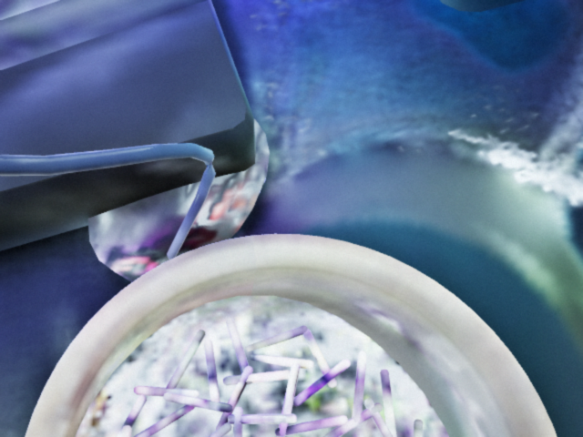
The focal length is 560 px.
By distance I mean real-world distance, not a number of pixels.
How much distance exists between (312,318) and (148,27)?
0.073m

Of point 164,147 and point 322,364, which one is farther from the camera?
point 322,364

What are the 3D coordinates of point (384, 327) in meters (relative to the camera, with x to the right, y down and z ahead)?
(0.020, 0.024, 0.121)

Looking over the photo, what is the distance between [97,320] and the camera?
0.107 meters

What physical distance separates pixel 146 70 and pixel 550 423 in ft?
0.344

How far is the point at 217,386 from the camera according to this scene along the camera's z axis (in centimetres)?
10.5

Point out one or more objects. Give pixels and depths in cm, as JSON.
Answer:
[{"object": "short pale rod", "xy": [268, 417], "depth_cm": 10.0}]

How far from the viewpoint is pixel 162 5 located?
0.068 meters

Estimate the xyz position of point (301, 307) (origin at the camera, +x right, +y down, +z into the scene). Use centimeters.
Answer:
(0.2, 1.8, 11.4)

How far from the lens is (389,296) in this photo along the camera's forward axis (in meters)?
0.109

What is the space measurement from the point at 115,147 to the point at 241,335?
0.046 metres

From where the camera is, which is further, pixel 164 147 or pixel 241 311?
pixel 241 311

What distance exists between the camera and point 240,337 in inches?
4.31

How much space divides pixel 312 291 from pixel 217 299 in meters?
0.021

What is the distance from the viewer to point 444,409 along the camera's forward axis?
119mm

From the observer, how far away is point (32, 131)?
0.114m

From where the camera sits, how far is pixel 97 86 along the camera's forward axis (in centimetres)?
11.9
